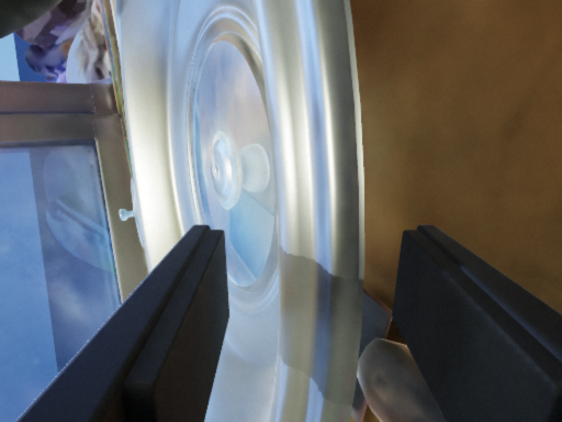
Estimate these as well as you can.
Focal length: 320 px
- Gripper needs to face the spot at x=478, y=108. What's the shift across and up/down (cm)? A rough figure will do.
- right: 5 cm / up: 4 cm
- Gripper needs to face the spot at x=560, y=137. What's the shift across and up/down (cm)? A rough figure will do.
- right: 6 cm / up: 3 cm
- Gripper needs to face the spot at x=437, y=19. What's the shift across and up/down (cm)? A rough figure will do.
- right: 4 cm / up: 6 cm
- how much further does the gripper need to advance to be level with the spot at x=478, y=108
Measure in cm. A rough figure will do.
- 3 cm
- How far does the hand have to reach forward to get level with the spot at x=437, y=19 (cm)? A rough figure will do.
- 5 cm
